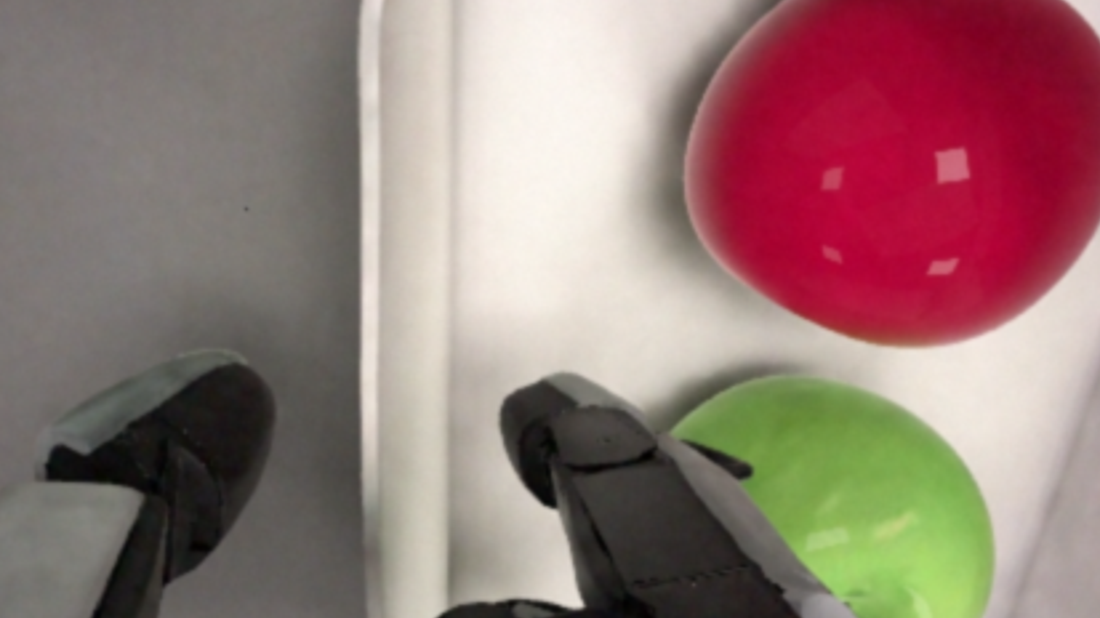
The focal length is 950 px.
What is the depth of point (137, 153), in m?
0.23
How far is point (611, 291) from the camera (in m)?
0.25
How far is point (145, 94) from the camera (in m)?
0.23
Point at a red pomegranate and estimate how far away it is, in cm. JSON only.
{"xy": [957, 123], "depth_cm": 15.5}
